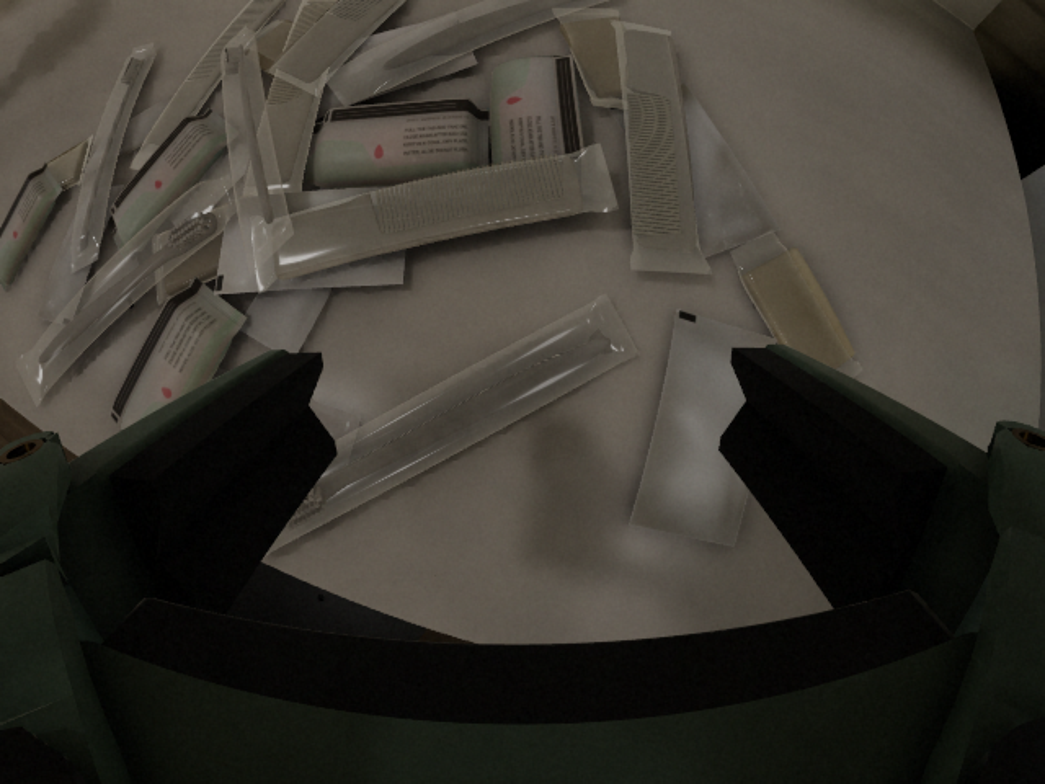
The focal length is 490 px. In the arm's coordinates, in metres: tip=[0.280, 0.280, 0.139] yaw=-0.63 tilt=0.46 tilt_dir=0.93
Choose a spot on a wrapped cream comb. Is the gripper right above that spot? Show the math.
Wrapped cream comb: pixel (466, 204)
Where the gripper would land: (526, 411)
Gap right in the picture ≈ -0.025 m
Gap up in the picture ≈ 0.085 m
Picture right, in the arm's axes = (cos(yaw), sin(yaw)) = (cos(-0.63), sin(-0.63)) = (0.808, -0.589)
Picture up, in the arm's axes = (-sin(yaw), cos(yaw)) = (0.589, 0.808)
Move = gap right × picture right + gap up × picture up = -0.025 × (0.808, -0.589) + 0.085 × (0.589, 0.808) = (0.030, 0.083) m
Target = tip + move = (0.280, 0.280) + (0.030, 0.083) = (0.310, 0.363) m
Distance to move = √(0.030² + 0.083²) = 0.088 m
Lined up (within 0.02 m)? 0.088 ≥ 0.02, so no
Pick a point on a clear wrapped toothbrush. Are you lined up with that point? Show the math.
Clear wrapped toothbrush: pixel (239, 95)
Where the gripper would land: (526, 411)
Gap right in the picture ≈ -0.150 m
Gap up in the picture ≈ 0.165 m
Picture right, in the arm's axes = (cos(yaw), sin(yaw)) = (cos(-0.63), sin(-0.63)) = (0.808, -0.589)
Picture up, in the arm's axes = (-sin(yaw), cos(yaw)) = (0.589, 0.808)
Move = gap right × picture right + gap up × picture up = -0.150 × (0.808, -0.589) + 0.165 × (0.589, 0.808) = (-0.024, 0.222) m
Target = tip + move = (0.280, 0.280) + (-0.024, 0.222) = (0.256, 0.502) m
Distance to move = √((-0.024)² + 0.222²) = 0.223 m
Lined up (within 0.02 m)? 0.223 ≥ 0.02, so no
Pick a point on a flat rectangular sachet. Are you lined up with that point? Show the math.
Flat rectangular sachet: pixel (722, 198)
Where the gripper would land: (526, 411)
Gap right in the picture ≈ 0.094 m
Gap up in the picture ≈ 0.099 m
Picture right, in the arm's axes = (cos(yaw), sin(yaw)) = (cos(-0.63), sin(-0.63)) = (0.808, -0.589)
Picture up, in the arm's axes = (-sin(yaw), cos(yaw)) = (0.589, 0.808)
Move = gap right × picture right + gap up × picture up = 0.094 × (0.808, -0.589) + 0.099 × (0.589, 0.808) = (0.134, 0.025) m
Target = tip + move = (0.280, 0.280) + (0.134, 0.025) = (0.414, 0.305) m
Distance to move = √(0.134² + 0.025²) = 0.136 m
Lined up (within 0.02 m)? 0.136 ≥ 0.02, so no
